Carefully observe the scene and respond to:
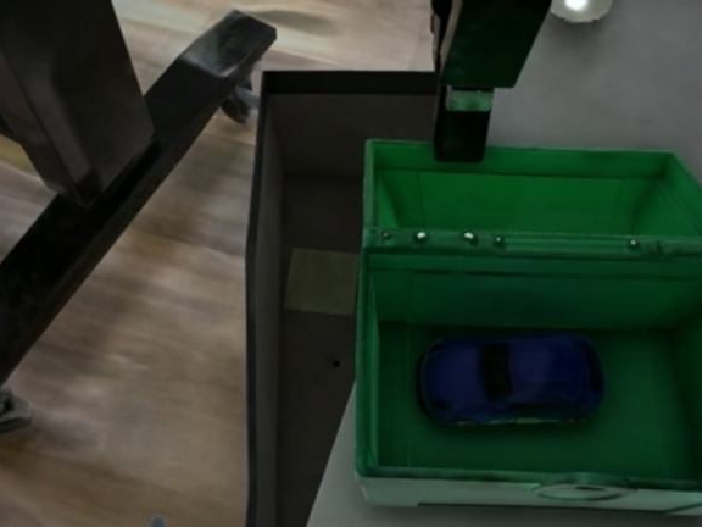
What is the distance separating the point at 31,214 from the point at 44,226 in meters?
0.215

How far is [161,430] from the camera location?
0.890 m

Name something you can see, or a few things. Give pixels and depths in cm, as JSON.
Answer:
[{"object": "green open box", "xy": [555, 211], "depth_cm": 32.2}, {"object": "blue toy car", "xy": [523, 370], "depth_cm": 26.1}, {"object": "note", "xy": [327, 286], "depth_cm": 52.7}]

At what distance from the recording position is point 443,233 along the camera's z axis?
0.821 feet

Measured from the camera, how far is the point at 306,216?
0.555 meters

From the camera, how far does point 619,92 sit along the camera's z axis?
14.06 inches

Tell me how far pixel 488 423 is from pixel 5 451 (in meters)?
0.775

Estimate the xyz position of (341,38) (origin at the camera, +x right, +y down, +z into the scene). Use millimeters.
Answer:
(-14, -362, 1175)

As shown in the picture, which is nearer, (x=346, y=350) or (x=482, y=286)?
(x=482, y=286)

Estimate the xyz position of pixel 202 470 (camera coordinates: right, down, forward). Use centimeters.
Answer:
(-17.4, 24.4, 86.9)

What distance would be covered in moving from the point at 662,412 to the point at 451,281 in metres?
0.102

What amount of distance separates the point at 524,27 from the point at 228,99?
85.7 centimetres

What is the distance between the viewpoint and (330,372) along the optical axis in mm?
499

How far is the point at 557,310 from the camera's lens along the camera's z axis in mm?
279

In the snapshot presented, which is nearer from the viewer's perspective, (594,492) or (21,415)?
(594,492)

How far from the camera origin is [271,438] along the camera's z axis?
1.484ft

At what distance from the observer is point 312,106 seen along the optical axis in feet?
1.652

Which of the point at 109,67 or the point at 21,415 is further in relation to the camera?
the point at 21,415
